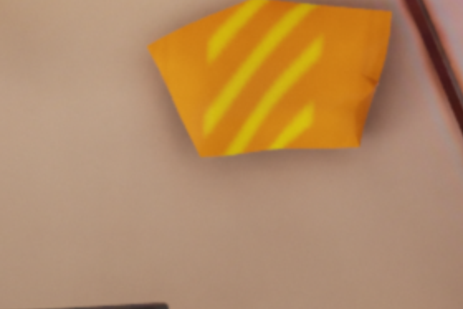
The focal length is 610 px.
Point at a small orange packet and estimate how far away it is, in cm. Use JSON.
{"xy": [225, 106], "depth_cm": 12.8}
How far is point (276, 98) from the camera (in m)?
0.130
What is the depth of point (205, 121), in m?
0.127
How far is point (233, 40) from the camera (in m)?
0.130
